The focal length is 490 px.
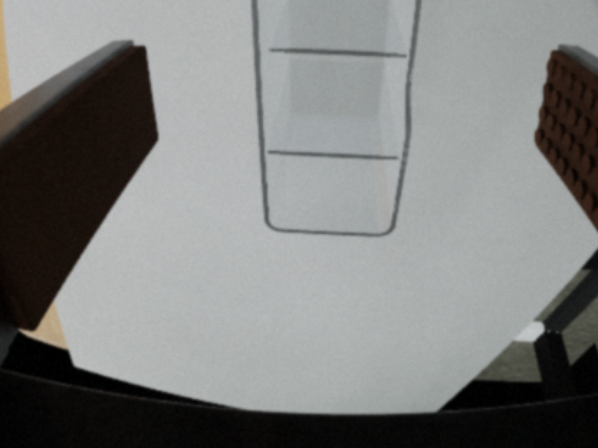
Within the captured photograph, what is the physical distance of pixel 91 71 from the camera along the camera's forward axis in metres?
0.07

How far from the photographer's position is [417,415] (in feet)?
0.07

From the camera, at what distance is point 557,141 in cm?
8.0

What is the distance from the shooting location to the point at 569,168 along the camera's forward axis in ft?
0.24

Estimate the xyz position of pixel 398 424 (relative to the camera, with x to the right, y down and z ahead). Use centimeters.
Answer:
(0.5, 1.0, 2.2)

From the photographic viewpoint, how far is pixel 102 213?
0.07 m

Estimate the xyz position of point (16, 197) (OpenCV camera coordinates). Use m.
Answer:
(-0.032, -0.002, 0.049)

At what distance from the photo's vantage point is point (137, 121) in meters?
0.08

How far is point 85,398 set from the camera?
0.02 m

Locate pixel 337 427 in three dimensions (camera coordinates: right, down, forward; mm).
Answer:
(2, 10, 22)

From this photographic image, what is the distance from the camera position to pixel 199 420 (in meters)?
0.02

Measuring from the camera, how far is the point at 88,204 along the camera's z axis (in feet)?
0.22
